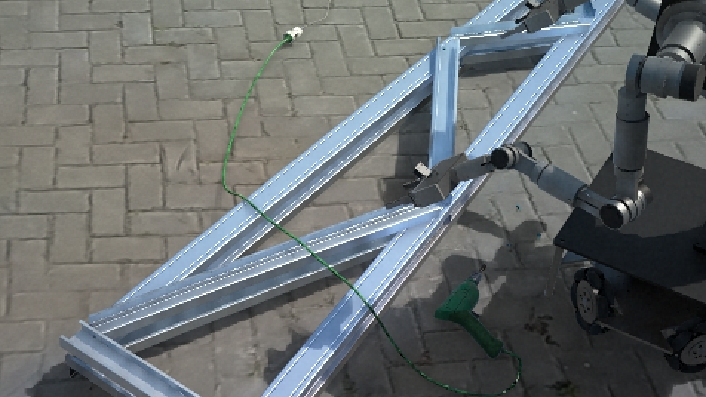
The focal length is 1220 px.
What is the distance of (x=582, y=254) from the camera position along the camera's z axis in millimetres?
2965

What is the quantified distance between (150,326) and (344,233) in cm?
58.0

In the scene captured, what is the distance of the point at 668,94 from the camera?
2.445 meters

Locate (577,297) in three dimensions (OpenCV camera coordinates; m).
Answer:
(0.582, 0.256, 3.221)

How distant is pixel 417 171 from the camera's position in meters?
2.861

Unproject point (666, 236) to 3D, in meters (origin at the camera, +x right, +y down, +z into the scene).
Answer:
(0.764, 0.092, 3.041)

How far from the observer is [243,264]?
313.4cm

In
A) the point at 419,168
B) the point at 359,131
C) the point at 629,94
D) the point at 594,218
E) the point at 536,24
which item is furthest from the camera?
the point at 359,131

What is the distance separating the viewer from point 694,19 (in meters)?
2.563

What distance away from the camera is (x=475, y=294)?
323.2cm

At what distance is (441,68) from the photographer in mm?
3914

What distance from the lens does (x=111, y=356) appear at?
9.401 feet

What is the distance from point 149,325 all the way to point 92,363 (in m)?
0.263

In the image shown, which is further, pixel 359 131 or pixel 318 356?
pixel 359 131

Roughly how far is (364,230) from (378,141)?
541 millimetres

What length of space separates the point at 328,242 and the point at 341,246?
2.13 inches

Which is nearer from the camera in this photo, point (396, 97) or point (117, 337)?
point (117, 337)

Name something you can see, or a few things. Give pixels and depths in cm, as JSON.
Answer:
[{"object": "green power drill", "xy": [448, 311], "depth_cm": 317.8}]
